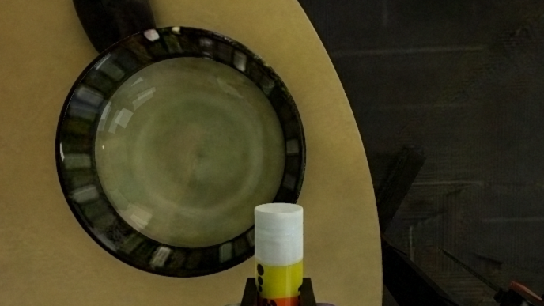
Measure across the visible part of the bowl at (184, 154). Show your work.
Physical size ~ 20.1 cm
Opposite edges: (101, 246), (256, 53)
Apparent size = sqrt((256 - 101)**2 + (246 - 53)**2) = 248 px
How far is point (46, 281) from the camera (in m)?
0.312
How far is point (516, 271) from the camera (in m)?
1.034
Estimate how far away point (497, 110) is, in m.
0.990
